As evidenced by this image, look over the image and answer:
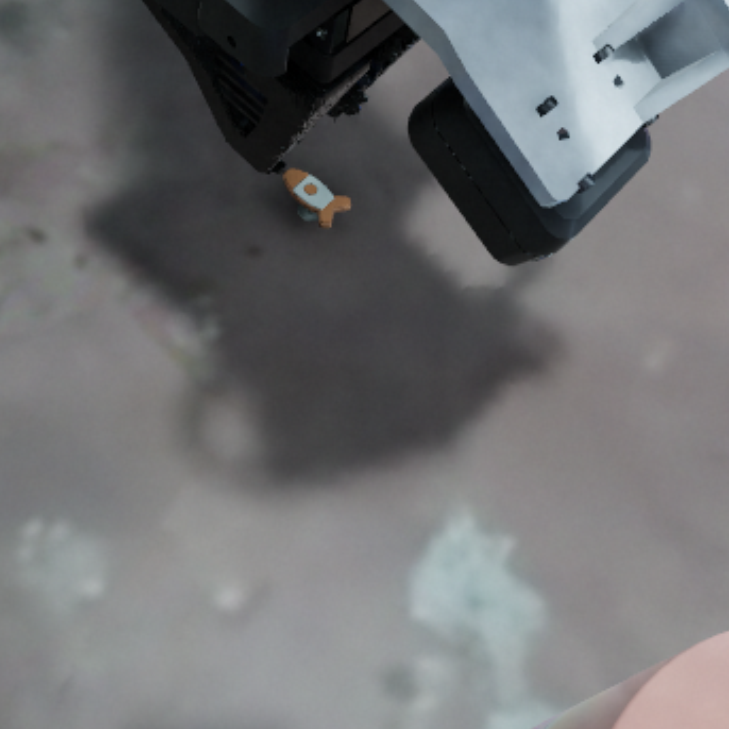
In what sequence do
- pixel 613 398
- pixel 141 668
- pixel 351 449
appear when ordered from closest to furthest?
pixel 141 668 < pixel 351 449 < pixel 613 398

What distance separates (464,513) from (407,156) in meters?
0.132

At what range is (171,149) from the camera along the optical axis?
36.7cm

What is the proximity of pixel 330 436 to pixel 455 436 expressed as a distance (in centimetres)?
4.0

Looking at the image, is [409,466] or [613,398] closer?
[409,466]

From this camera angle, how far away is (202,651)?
0.961ft

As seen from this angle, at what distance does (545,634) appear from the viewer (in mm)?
308

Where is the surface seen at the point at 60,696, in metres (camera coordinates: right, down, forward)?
(-0.081, 0.088, 0.283)

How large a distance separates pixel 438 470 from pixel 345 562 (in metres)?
0.042

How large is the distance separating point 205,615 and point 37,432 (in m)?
0.073

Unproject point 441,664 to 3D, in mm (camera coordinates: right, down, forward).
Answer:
(22, 87, 300)

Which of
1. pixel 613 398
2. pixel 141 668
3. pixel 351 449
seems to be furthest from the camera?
pixel 613 398

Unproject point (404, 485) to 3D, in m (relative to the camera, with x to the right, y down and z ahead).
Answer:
(0.012, 0.037, 0.324)

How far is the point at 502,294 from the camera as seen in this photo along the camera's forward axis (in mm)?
361

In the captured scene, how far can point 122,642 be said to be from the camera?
0.956 feet

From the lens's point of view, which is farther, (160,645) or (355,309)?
(355,309)

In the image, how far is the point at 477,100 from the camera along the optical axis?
21.1 cm

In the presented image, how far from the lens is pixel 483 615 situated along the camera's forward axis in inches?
12.15

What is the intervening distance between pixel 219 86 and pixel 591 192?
4.52 inches

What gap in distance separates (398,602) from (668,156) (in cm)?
20.1

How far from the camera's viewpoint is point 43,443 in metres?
0.315

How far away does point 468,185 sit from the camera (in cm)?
23.0
